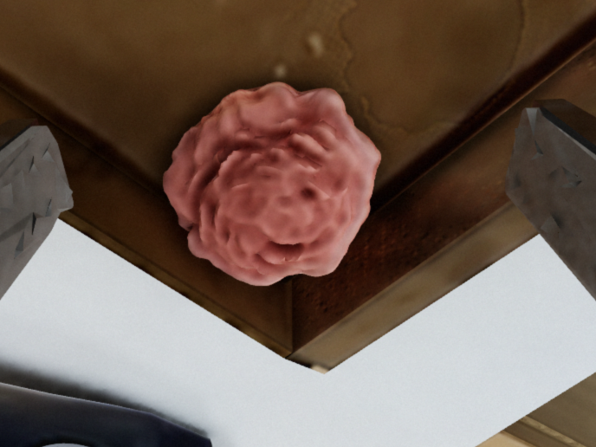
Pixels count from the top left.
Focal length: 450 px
Operator: Say the depth of the pink peony at (307, 185).
a) 2 centimetres
b) 11 centimetres
c) 5 centimetres
d) 1 centimetre
Robot: b)
Operator: Depth to pixel (93, 248), please.
a) 10 centimetres
b) 19 centimetres
Robot: b)
Operator: Less than 8.5 centimetres between the lens and pixel (240, 223)?
a) Yes
b) No
Robot: b)
Operator: Estimate depth: pixel (412, 93).
a) 12 centimetres
b) 21 centimetres
c) 39 centimetres
d) 6 centimetres
Robot: a)
Operator: the depth at pixel (415, 117)?
a) 3 centimetres
b) 6 centimetres
c) 12 centimetres
Robot: c)
Operator: Say which is more distant from the camera: pixel (568, 331) or pixel (549, 439).
a) pixel (549, 439)
b) pixel (568, 331)
Robot: a)
